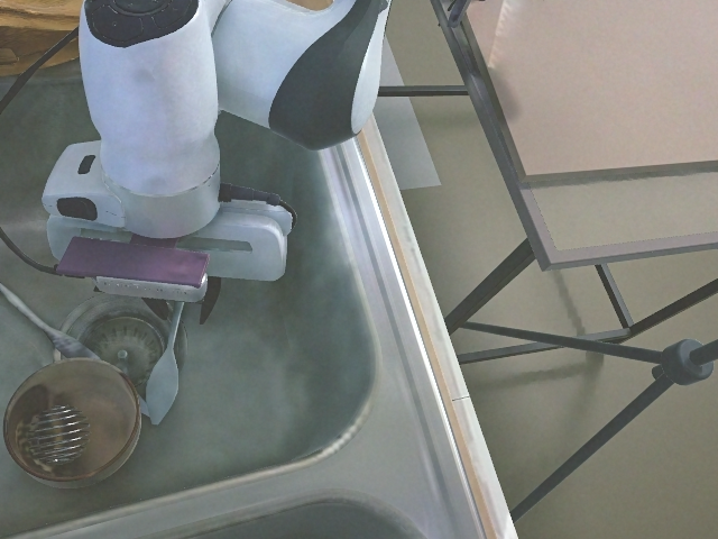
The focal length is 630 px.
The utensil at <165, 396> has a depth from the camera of 62.9 cm.
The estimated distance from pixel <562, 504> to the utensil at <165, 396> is 121.2 cm.
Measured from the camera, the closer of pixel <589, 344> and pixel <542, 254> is pixel <542, 254>.
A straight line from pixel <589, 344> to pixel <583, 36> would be 50.2 cm long.
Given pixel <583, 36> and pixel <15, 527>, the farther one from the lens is pixel <583, 36>.
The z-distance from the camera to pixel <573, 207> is 82.3 cm.
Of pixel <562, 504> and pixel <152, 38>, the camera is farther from pixel <562, 504>.
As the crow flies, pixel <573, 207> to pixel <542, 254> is 8.7 cm.
